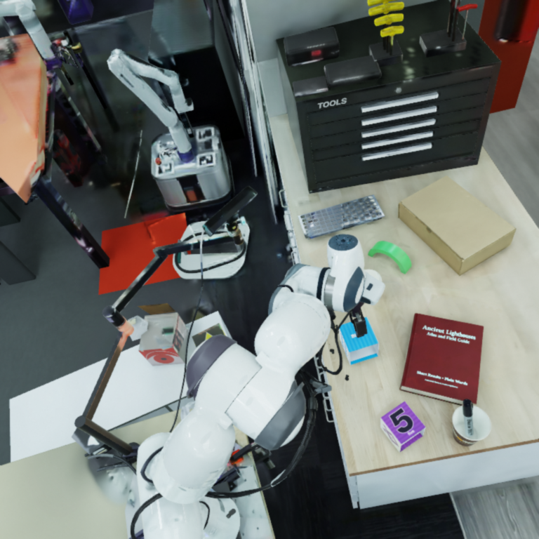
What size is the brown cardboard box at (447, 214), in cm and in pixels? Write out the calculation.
Actual size ≈ 33.2 cm
Endpoints: (421, 189), (491, 256)
Size in pixels = sqrt((491 - 421)^2 + (256 - 189)^2) = 97 px
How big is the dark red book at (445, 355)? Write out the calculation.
Actual size ≈ 24.5 cm
Endpoints: (437, 399), (452, 320)
Size in pixels = sqrt((452 - 437)^2 + (399 - 320)^2) = 80 px
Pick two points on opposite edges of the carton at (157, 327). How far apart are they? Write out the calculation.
Actual size ≈ 23.9 cm
Endpoints: (156, 304), (161, 365)
Size in pixels = sqrt((161 - 156)^2 + (365 - 304)^2) = 61 px
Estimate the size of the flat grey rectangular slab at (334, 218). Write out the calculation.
Actual size ≈ 30.0 cm
Endpoints: (301, 228), (379, 206)
Size in pixels = sqrt((379 - 301)^2 + (228 - 206)^2) = 81 px
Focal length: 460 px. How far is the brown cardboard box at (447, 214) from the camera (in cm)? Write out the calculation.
Distance = focal length * actual size / size in pixels = 460 * 33.2 / 97 = 157.4 cm
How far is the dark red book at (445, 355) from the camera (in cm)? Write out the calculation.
Distance = focal length * actual size / size in pixels = 460 * 24.5 / 80 = 140.9 cm
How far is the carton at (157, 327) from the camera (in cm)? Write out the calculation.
Distance = focal length * actual size / size in pixels = 460 * 23.9 / 61 = 180.2 cm
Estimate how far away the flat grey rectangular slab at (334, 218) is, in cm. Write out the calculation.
Distance = focal length * actual size / size in pixels = 460 * 30.0 / 81 = 170.4 cm
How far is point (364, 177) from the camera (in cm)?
179.6
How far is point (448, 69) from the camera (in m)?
1.475
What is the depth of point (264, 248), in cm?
285.9
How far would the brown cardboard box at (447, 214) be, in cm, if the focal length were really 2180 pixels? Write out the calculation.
Distance = focal length * actual size / size in pixels = 2180 * 33.2 / 97 = 746.1 cm
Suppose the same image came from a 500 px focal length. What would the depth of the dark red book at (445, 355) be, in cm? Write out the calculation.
Distance = focal length * actual size / size in pixels = 500 * 24.5 / 80 = 153.1 cm
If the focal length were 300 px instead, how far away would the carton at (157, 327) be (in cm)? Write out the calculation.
Distance = focal length * actual size / size in pixels = 300 * 23.9 / 61 = 117.5 cm
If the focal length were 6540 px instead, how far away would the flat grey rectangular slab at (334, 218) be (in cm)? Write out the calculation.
Distance = focal length * actual size / size in pixels = 6540 * 30.0 / 81 = 2422.2 cm
